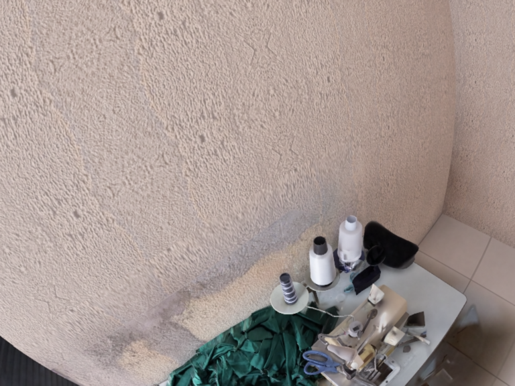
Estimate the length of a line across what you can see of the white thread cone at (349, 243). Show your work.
Physical size: about 7.5 cm
Opposite edges: (337, 244), (362, 243)
Size in the image = sqrt((362 - 337)^2 + (244 - 243)^2) = 25 px
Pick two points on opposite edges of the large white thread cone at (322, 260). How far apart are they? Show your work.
Physical size: about 7.2 cm
Opposite edges: (309, 262), (333, 260)
Size in the image = sqrt((333 - 309)^2 + (262 - 260)^2) = 24 px
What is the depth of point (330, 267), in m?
0.735
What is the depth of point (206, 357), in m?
0.730
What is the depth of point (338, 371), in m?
0.584
